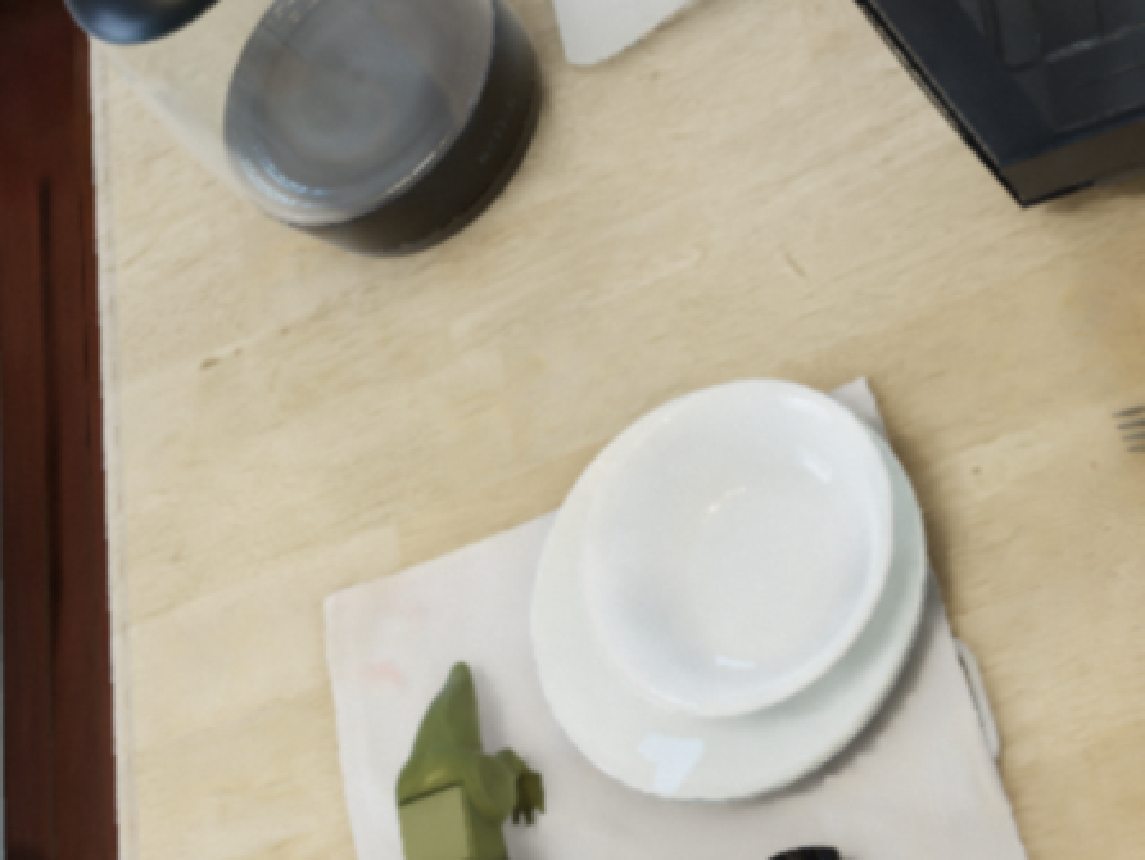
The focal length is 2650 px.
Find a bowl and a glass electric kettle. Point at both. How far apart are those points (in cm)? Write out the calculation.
Bowl: at (745, 594), depth ~ 104.9 cm
Glass electric kettle: at (404, 96), depth ~ 116.2 cm
Difference across the image ~ 23.9 cm
Depth difference = 116.2 - 104.9 = 11.3 cm
Distance = sqrt(difference across the image**2 + depth difference**2) = sqrt(23.9**2 + 11.3**2) = 26.4 cm
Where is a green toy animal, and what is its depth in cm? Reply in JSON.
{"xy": [458, 791], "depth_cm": 103.4}
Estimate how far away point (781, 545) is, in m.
1.049
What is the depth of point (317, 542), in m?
1.206
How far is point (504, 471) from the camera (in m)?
1.162
